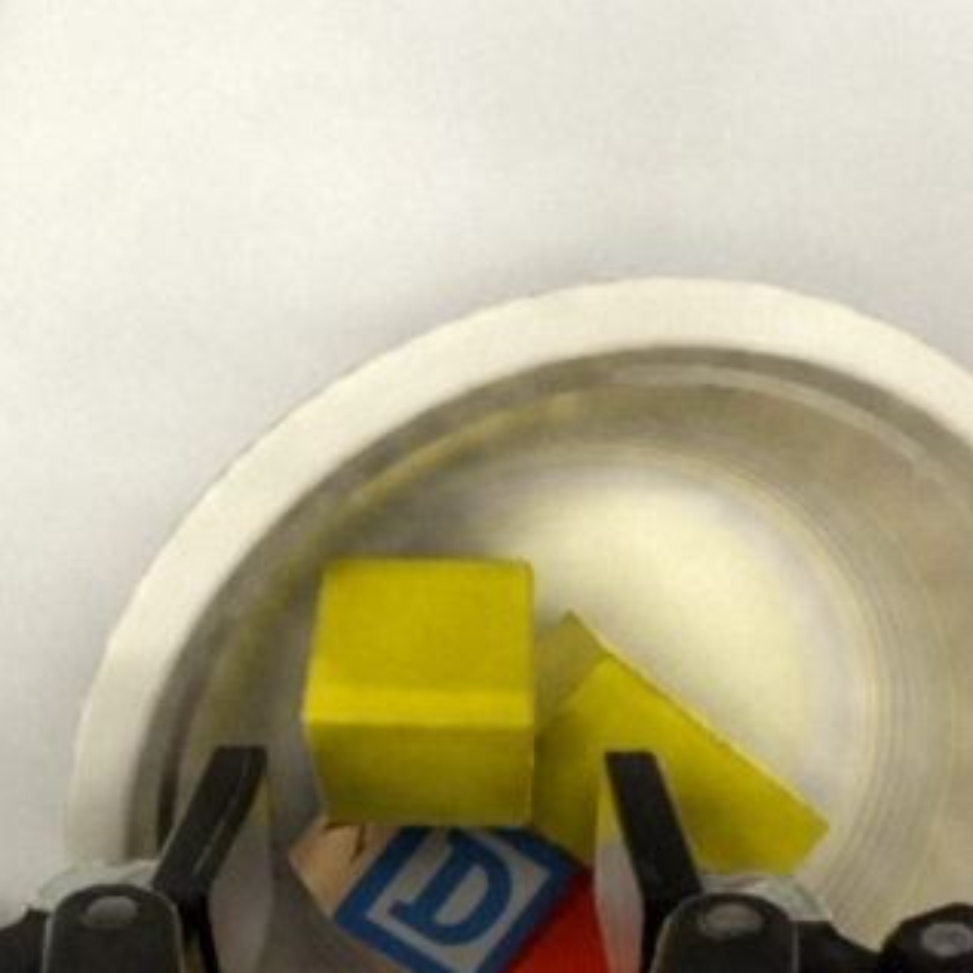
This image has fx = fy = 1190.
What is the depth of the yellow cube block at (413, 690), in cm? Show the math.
Physical size ≈ 2.8 cm
Edges: (304, 690), (533, 690)
Size in pixels = 533 − 304 = 229 px
Distance from the camera = focal length × physical size / size in pixels = 1190 × 2.8 / 229 = 14.6 cm
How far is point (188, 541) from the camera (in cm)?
13.5
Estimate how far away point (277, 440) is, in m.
0.14
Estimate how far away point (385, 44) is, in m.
0.20
